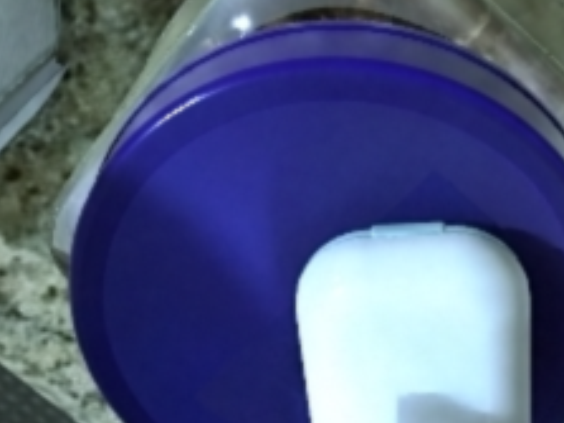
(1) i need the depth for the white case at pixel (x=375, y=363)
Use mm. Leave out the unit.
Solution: 201
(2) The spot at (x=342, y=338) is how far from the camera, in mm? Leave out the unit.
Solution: 199
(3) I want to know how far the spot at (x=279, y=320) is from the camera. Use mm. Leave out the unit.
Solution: 225
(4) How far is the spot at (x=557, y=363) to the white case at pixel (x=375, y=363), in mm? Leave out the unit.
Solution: 46
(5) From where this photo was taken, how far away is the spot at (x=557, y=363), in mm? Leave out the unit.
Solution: 222
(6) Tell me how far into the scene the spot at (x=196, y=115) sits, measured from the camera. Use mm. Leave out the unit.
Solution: 206
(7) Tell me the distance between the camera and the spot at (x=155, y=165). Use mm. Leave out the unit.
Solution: 212
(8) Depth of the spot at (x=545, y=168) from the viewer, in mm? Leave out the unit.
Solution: 202
